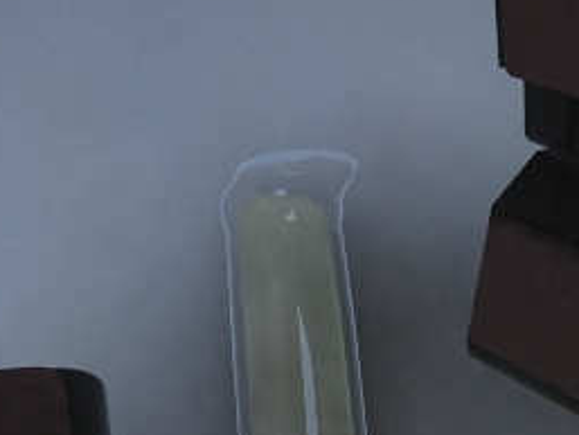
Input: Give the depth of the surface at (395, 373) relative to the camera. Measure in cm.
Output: 20 centimeters
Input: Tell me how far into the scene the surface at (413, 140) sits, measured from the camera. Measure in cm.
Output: 21 centimeters
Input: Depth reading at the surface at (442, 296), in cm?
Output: 20 centimeters
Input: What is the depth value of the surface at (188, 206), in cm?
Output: 21 centimeters
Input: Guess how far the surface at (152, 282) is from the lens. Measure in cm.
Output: 21 centimeters
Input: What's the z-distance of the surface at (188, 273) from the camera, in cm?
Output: 21 centimeters
